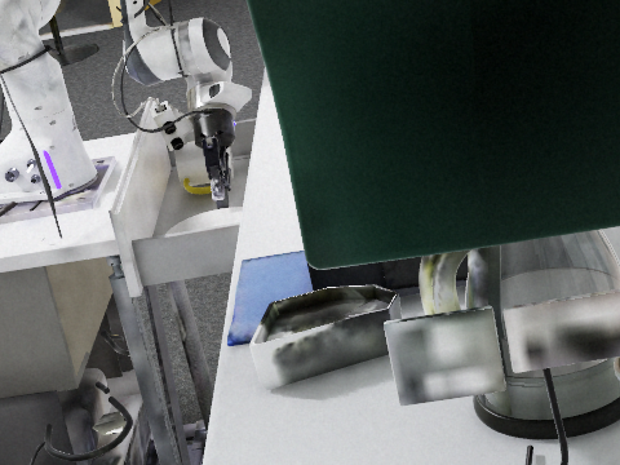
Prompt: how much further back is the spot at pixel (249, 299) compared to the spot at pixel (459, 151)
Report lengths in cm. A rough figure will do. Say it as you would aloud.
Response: seventy-seven centimetres

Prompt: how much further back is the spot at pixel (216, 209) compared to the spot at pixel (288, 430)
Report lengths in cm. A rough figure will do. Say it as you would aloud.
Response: one hundred sixteen centimetres

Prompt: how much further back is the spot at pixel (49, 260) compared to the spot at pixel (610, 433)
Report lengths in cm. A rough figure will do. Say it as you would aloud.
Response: one hundred seventeen centimetres

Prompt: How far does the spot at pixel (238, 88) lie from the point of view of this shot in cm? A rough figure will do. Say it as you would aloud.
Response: two hundred ninety-four centimetres

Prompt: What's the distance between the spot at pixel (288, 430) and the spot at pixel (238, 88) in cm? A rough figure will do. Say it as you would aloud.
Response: one hundred twenty-six centimetres

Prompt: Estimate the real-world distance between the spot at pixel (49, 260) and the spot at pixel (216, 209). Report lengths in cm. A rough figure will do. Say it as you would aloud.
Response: thirty-one centimetres

